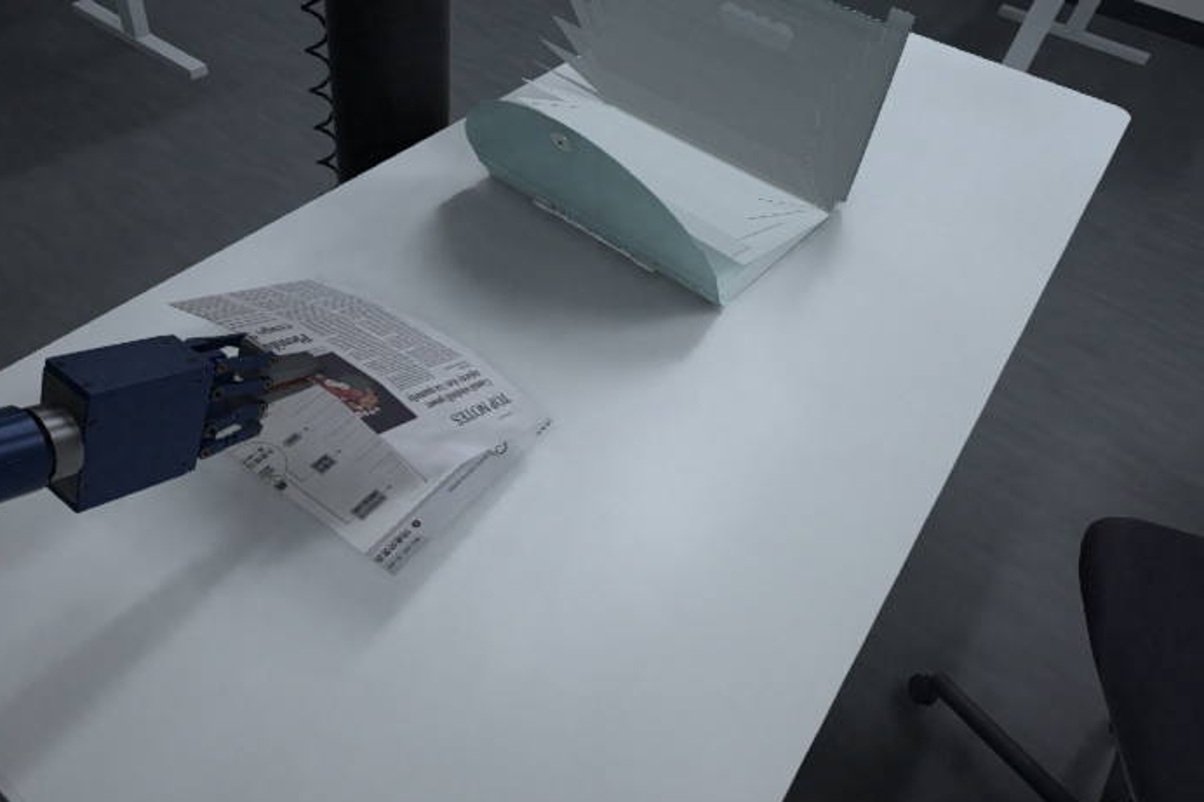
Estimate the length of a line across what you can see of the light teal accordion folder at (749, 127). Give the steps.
Actual size ≈ 37.4 cm
Opposite edges: (565, 35), (853, 179)
Size in pixels = √((853 - 565)² + (179 - 35)²) = 322 px
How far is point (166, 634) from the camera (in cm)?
59.5
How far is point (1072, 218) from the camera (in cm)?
110.0
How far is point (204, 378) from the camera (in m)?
0.512
